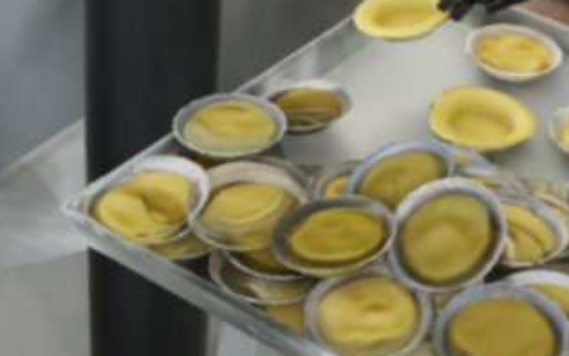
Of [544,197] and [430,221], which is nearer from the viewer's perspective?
[430,221]

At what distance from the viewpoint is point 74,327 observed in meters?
1.641

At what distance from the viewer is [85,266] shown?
172.8 cm

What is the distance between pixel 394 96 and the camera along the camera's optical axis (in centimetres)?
104.2

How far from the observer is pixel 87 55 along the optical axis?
1.302 metres

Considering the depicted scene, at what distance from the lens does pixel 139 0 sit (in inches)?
48.36

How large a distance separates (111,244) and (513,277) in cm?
24.4

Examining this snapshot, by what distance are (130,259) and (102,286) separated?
599mm

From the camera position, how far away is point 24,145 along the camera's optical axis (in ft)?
7.575

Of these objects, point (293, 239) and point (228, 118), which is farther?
point (228, 118)

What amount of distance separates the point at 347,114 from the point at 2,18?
124.2cm

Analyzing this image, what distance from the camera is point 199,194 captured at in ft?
2.918

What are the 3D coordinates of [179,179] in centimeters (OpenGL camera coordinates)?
(-6.7, -0.1, -90.1)

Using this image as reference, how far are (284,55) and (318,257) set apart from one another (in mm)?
1070

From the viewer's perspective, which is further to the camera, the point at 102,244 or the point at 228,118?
the point at 228,118

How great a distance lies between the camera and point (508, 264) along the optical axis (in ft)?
2.697

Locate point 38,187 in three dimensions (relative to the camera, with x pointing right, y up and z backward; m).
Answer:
(-0.390, -0.014, -2.256)
